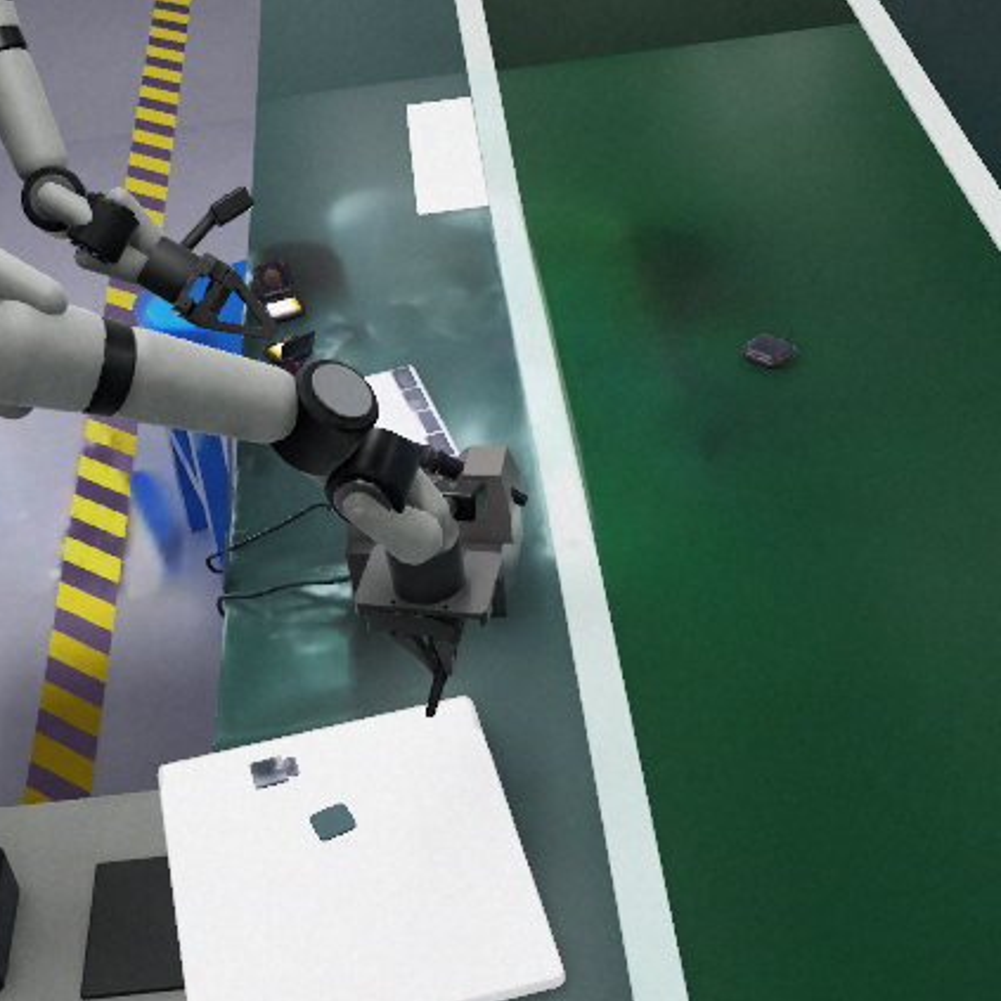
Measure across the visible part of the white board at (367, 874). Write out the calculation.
Actual size: about 26.5 cm
Edges: (177, 920), (517, 838)
Size in pixels = sqrt((517 - 177)^2 + (920 - 838)^2) = 350 px
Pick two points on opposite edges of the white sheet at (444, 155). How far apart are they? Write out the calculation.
Actual size: about 8.7 cm
Edges: (412, 160), (480, 151)
Size in pixels = sqrt((480 - 412)^2 + (160 - 151)^2) = 69 px
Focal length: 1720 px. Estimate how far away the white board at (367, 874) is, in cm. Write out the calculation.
Depth = focal length * actual size / size in pixels = 1720 * 26.5 / 350 = 130.2 cm
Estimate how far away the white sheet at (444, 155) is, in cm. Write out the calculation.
Depth = focal length * actual size / size in pixels = 1720 * 8.7 / 69 = 216.9 cm
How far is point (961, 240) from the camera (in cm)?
190.5
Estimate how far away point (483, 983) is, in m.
1.222
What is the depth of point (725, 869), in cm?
129.1
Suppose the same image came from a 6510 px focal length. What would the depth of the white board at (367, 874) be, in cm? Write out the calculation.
Depth = focal length * actual size / size in pixels = 6510 * 26.5 / 350 = 492.9 cm
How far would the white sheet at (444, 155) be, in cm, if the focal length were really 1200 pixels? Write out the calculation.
Depth = focal length * actual size / size in pixels = 1200 * 8.7 / 69 = 151.3 cm
